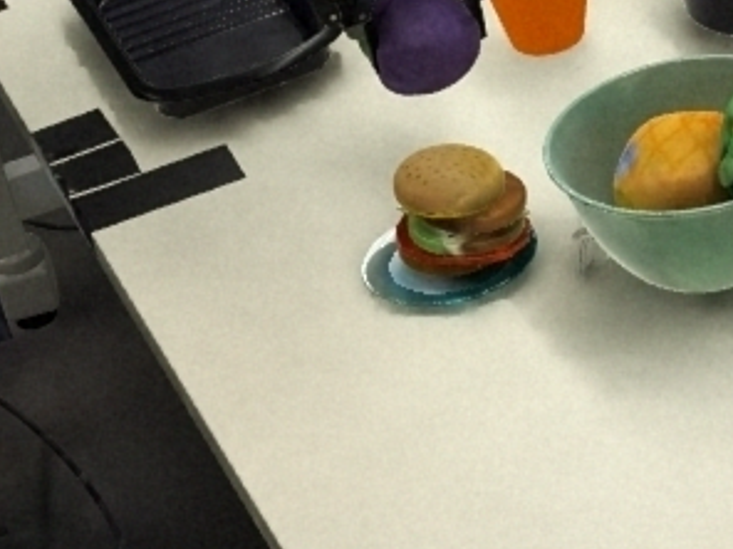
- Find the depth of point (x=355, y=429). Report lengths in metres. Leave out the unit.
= 1.63
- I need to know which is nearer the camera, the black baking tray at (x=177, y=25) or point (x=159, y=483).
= black baking tray at (x=177, y=25)
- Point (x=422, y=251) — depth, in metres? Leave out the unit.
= 1.71
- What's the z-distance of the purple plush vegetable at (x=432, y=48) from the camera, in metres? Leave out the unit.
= 1.76
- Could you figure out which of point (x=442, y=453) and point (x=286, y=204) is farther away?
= point (x=286, y=204)
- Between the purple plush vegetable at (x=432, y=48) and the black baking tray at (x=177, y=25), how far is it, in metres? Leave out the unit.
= 0.35
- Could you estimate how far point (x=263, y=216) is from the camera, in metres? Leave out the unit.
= 1.83
